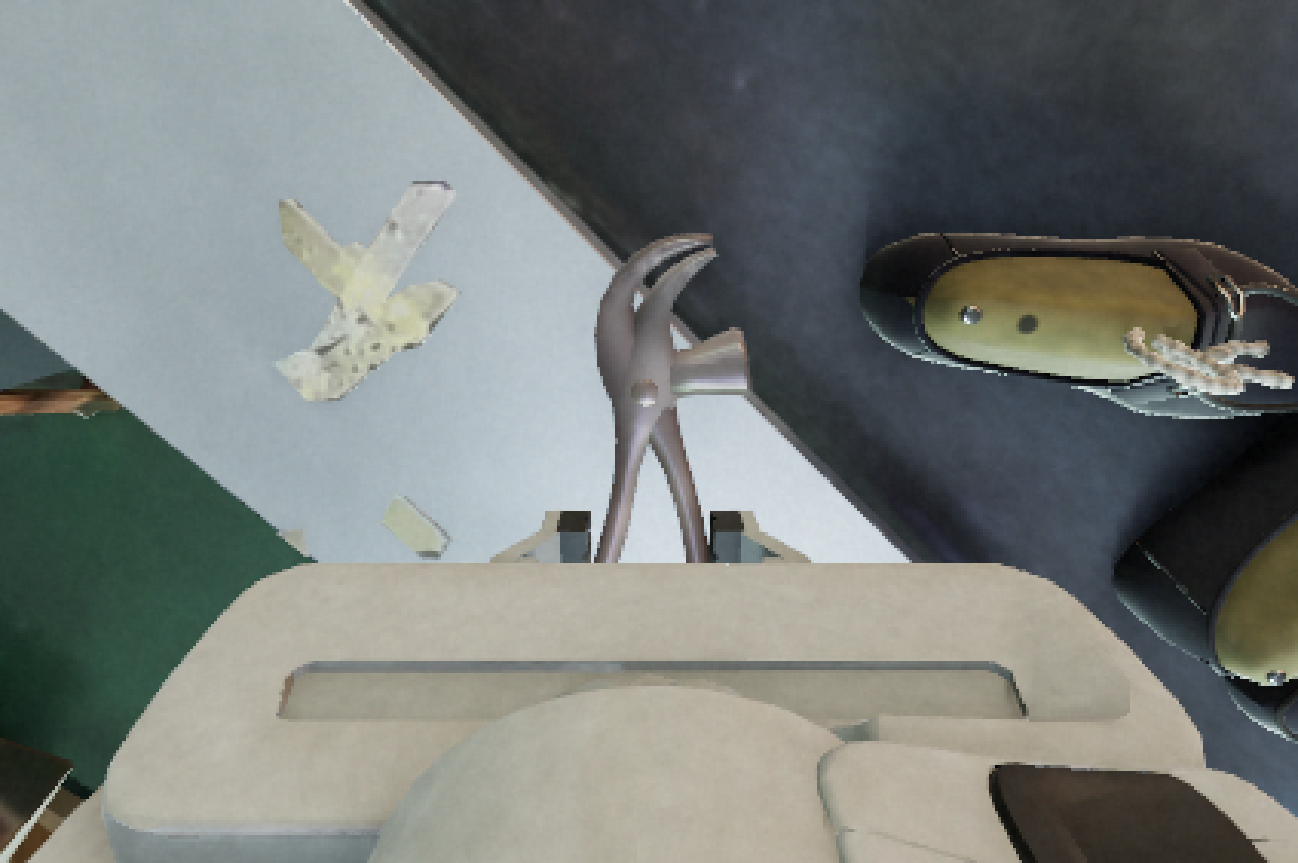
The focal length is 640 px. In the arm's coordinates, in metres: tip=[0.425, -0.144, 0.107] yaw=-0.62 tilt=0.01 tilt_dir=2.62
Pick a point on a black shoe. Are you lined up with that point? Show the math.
Black shoe: at (1112, 328)
Where the gripper would land: (651, 427)
Gap right in the picture: about 0.180 m
Gap up in the picture: about 0.061 m
Picture right, in the arm's axes = (cos(yaw), sin(yaw)) = (cos(-0.62), sin(-0.62)) = (0.814, -0.581)
Picture up, in the arm's axes = (-sin(yaw), cos(yaw)) = (0.581, 0.814)
Move = gap right * picture right + gap up * picture up = 0.180 * (0.814, -0.581) + 0.061 * (0.581, 0.814) = (0.182, -0.055) m
Target = tip + move = (0.425, -0.144) + (0.182, -0.055) = (0.607, -0.199) m
Length of the move = sqrt(0.182^2 + (-0.055)^2) = 0.190 m
Lined up (within 0.02 m)? 0.190 >= 0.02, so no
